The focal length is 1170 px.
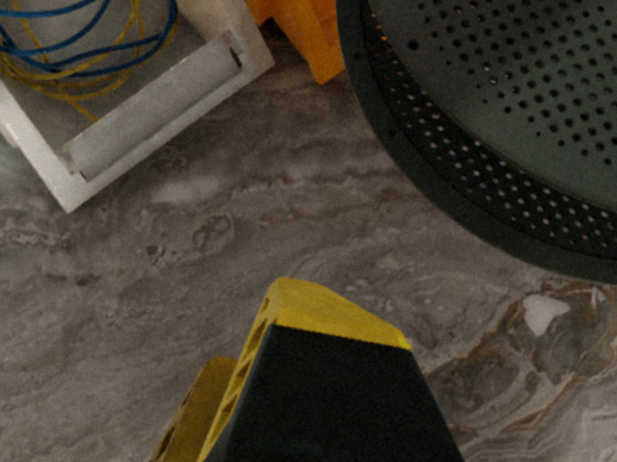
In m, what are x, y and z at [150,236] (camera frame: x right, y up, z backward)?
(-0.075, -0.003, -0.555)

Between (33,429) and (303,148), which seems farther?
(303,148)

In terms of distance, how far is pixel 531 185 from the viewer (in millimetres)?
376

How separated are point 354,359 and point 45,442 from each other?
294mm

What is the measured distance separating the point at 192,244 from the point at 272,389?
0.999 ft

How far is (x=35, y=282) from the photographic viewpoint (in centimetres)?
54.6

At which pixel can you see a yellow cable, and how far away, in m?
(14, 69), 0.543 m

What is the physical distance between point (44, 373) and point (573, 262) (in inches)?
10.60

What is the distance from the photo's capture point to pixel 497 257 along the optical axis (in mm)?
559

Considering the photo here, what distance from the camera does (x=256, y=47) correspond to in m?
0.542

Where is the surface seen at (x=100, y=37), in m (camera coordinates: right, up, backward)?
(-0.104, 0.097, -0.581)

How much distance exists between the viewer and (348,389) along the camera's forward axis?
0.264 meters

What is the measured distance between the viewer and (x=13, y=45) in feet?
1.759

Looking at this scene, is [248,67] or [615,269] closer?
[615,269]

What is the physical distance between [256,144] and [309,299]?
293 millimetres

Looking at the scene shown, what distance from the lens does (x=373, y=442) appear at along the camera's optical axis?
259 mm

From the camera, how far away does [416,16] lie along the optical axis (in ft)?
1.053

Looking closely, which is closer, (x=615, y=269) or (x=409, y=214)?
(x=615, y=269)
